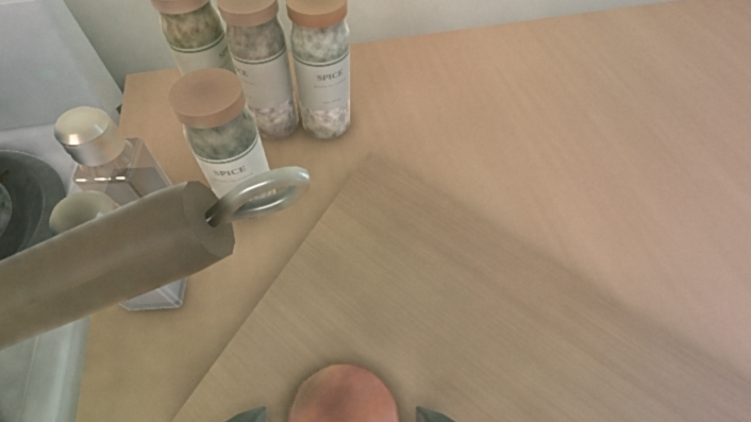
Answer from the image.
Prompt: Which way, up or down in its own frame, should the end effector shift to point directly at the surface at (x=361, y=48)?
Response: Go up.

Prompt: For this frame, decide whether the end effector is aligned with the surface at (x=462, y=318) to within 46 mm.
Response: no

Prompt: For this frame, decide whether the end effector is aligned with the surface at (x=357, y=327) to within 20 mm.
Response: no

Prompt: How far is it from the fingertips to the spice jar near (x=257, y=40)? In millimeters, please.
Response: Distance is 265 mm.

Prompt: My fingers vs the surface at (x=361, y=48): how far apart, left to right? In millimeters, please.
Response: 21 mm right, roughly.

